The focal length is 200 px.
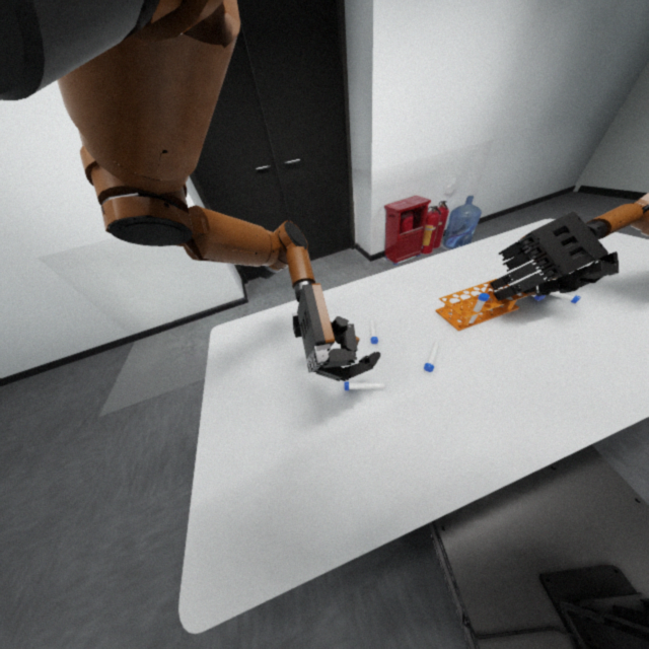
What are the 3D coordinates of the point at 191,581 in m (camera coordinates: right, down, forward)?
(-0.209, 0.403, 0.320)

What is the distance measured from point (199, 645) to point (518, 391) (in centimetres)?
132.4

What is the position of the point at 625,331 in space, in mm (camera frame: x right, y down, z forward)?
(752, 16, 511)

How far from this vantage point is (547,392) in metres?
0.437

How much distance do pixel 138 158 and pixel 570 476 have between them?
113.1 cm

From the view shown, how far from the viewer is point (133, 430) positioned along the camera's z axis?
1323 millimetres

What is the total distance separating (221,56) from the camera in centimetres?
14.6

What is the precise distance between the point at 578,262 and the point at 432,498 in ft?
1.979

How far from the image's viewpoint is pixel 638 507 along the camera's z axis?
1.716 ft

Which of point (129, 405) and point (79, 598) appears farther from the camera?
point (129, 405)

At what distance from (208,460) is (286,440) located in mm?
172

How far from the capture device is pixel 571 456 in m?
0.611

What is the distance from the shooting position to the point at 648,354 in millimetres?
462

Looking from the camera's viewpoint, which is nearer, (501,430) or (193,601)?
(193,601)

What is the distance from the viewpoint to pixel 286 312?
30.01 inches

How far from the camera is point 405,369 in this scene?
20.66 inches
